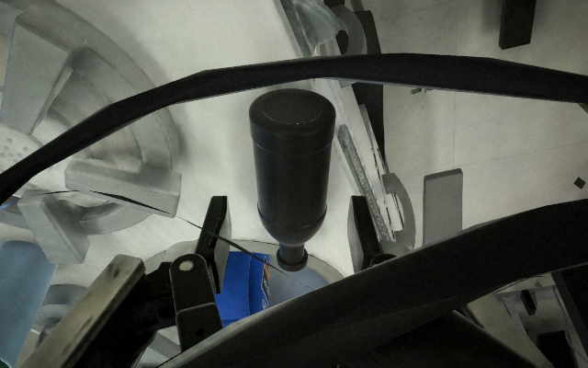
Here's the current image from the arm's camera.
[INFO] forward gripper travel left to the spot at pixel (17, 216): 0.8in
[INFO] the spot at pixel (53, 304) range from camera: 10.4in
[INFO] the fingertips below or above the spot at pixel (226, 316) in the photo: above
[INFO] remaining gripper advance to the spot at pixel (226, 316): 1.0in
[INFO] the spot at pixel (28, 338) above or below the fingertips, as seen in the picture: below
